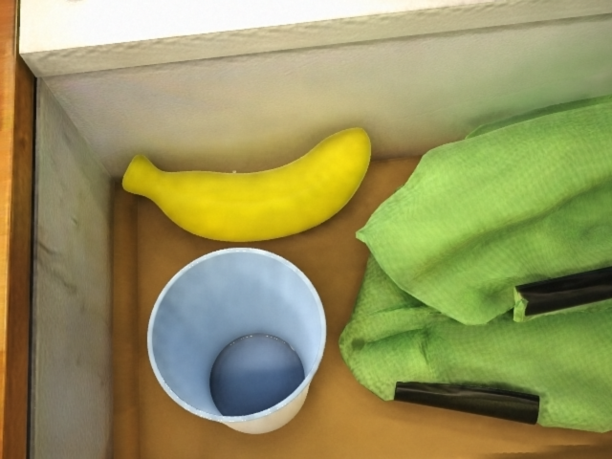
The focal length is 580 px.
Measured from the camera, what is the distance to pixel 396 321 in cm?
22.2

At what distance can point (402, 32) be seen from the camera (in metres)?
0.183

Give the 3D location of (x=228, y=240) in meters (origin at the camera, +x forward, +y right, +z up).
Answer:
(0.235, -0.031, -0.004)

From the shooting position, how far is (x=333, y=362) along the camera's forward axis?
0.221 metres

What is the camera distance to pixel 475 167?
19.7cm

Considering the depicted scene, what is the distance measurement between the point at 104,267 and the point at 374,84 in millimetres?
121

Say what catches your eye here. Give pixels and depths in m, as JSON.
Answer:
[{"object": "yellow banana", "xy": [272, 216], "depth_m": 0.229}]

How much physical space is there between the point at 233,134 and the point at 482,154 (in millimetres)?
94

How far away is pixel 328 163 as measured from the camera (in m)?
0.229

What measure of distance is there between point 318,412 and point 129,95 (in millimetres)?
130

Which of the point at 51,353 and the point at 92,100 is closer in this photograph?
the point at 51,353

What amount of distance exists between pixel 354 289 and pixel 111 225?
10.2 cm

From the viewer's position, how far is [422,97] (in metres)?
0.225

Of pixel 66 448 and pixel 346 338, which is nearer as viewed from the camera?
pixel 66 448

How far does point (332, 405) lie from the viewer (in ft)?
0.704

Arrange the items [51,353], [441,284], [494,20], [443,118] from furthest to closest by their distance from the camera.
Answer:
[443,118] > [441,284] > [494,20] > [51,353]

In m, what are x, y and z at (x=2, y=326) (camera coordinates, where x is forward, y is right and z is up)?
(0.139, -0.073, -0.023)

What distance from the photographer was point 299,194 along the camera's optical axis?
22.7 cm
